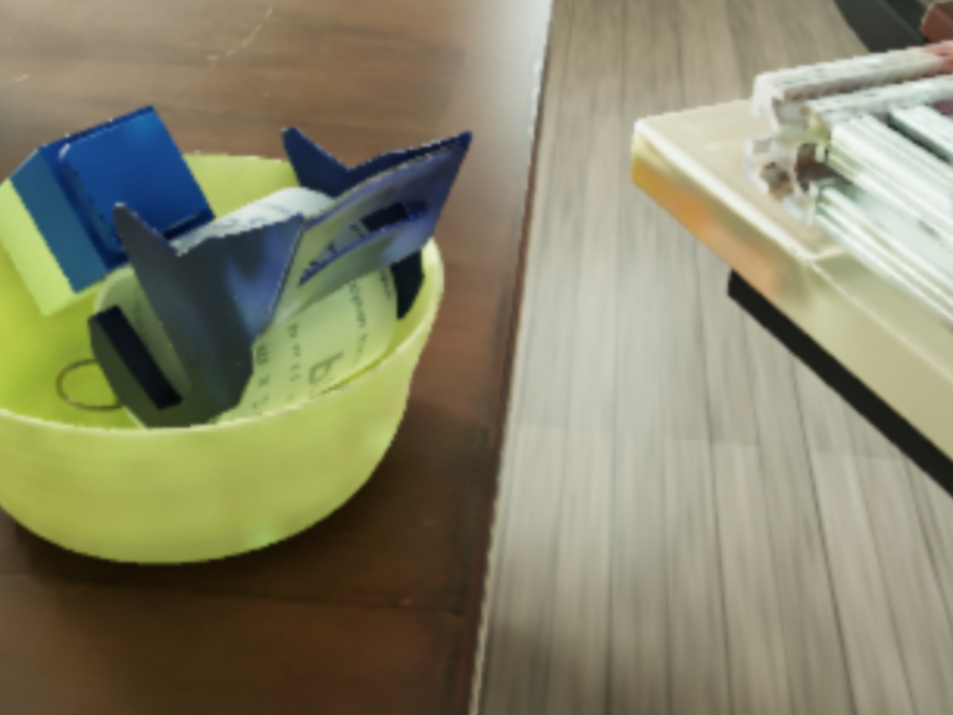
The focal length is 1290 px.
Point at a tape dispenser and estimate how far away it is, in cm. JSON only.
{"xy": [289, 288], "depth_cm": 26.4}
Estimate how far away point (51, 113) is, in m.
0.479
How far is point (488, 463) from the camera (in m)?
0.319
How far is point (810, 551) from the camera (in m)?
1.372
